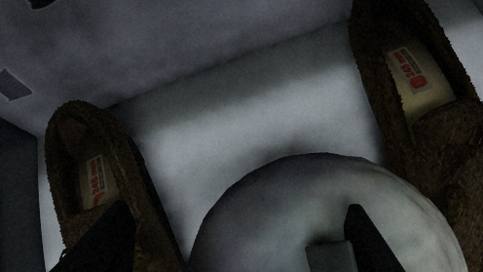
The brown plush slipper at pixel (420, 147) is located 155 mm from the end effector's fingertips.
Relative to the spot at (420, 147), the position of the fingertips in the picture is lower.
